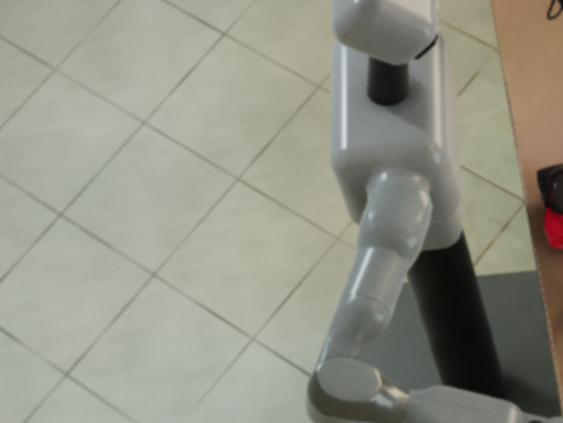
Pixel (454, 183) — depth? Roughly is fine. 3.5 m
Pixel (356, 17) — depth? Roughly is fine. 3.1 m
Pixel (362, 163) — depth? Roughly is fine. 3.4 m
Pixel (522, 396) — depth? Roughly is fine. 4.3 m
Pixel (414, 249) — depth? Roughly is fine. 3.3 m
